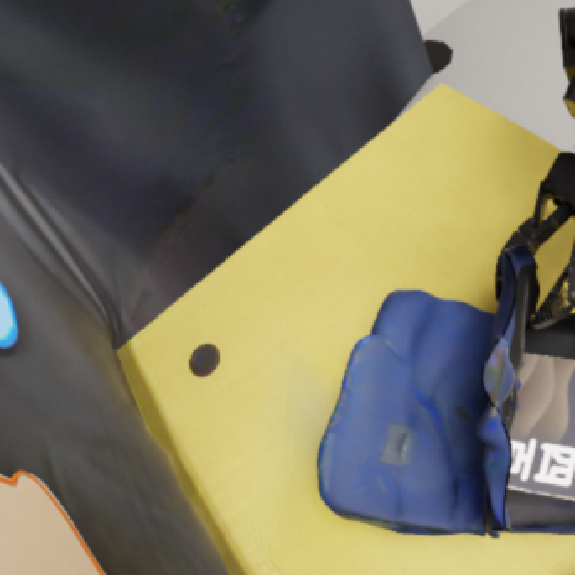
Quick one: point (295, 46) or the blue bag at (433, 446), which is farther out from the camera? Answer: Point (295, 46), I'd say.
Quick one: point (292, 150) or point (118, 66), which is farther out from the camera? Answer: Point (292, 150), I'd say.
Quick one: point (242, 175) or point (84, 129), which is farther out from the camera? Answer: Point (242, 175), I'd say.
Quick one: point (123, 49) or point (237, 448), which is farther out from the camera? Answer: Point (123, 49), I'd say.
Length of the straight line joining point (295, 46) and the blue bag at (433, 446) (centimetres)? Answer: It comes to 125.3 centimetres.
